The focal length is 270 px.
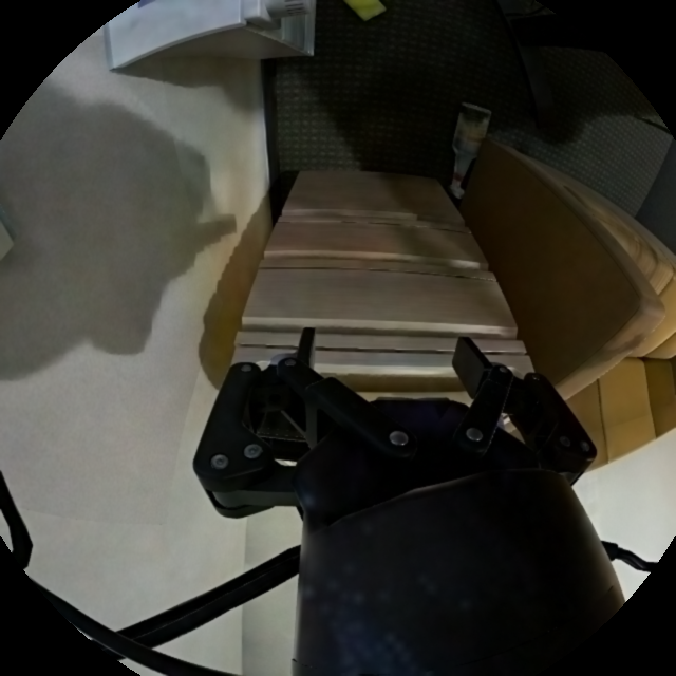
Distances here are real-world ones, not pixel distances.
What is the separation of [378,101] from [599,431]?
1.322 meters

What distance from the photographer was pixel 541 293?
38.1 cm

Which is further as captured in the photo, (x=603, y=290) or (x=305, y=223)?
(x=305, y=223)

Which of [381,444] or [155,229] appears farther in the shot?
[155,229]

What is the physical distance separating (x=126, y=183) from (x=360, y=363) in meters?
0.318

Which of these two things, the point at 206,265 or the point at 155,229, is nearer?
the point at 155,229

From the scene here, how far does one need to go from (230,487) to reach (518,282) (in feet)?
1.879

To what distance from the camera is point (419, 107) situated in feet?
1.742

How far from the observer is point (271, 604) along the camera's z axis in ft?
1.540

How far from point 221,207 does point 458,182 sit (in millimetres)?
675

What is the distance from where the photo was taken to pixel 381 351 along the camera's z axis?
31.3 centimetres

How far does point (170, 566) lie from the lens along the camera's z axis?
0.755ft

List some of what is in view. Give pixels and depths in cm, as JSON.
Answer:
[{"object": "bottle", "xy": [469, 133], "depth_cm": 51.5}, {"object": "drawer", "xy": [405, 194], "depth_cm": 55.2}]

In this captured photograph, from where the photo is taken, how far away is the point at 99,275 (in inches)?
6.66

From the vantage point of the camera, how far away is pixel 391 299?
0.354 m

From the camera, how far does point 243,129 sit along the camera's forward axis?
1.350ft

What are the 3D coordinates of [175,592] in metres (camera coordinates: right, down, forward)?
(-0.241, 0.377, 0.218)

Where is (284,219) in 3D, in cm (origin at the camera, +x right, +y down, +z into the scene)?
(-10.3, -22.9, 47.8)
